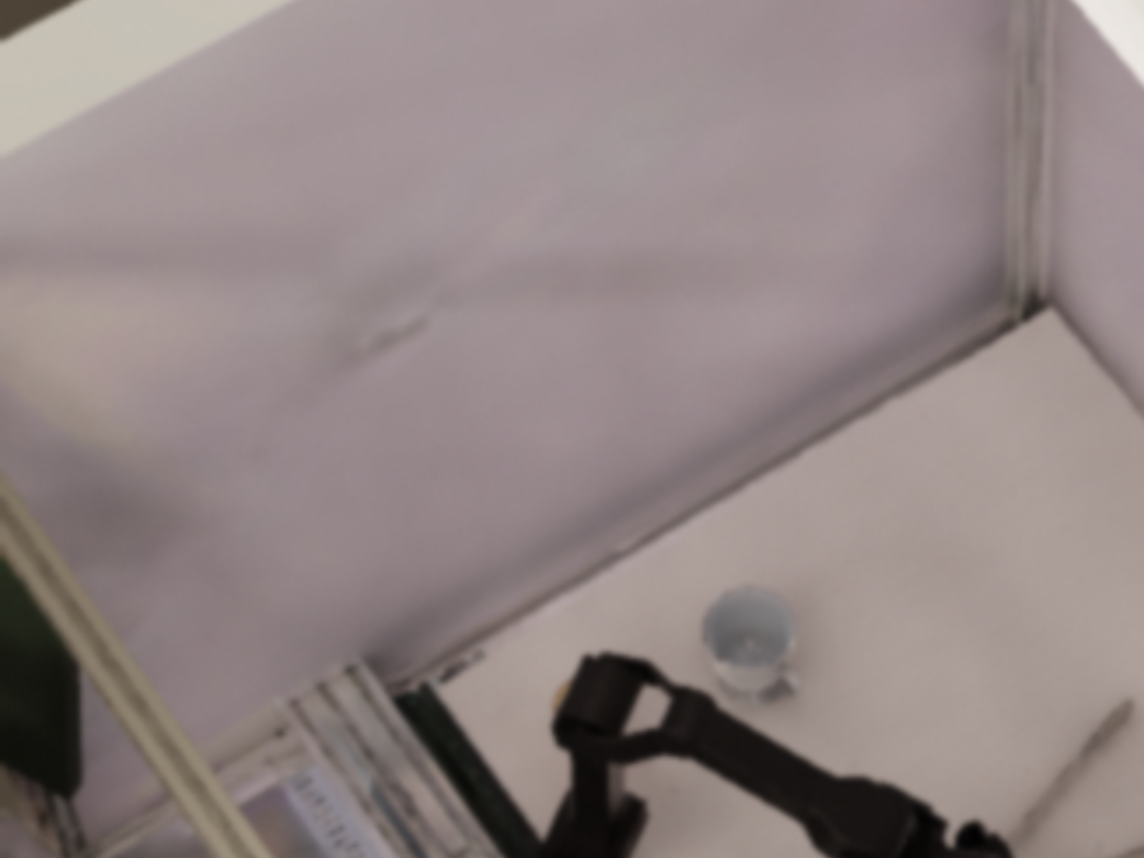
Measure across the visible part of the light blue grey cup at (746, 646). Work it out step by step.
Physical size ≈ 7.8 cm
Endpoints: (708, 651), (793, 641)
Apparent size = √((793 − 708)² + (651 − 641)²) = 86 px
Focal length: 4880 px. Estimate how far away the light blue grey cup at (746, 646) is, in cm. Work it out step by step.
Distance = focal length × physical size ÷ apparent size = 4880 × 7.8 ÷ 86 = 442.6 cm
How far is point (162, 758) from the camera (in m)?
3.332
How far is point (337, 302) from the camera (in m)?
4.031
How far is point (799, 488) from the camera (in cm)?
460.0
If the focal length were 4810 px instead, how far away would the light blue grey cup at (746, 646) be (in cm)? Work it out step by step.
Distance = focal length × physical size ÷ apparent size = 4810 × 7.8 ÷ 86 = 436.3 cm
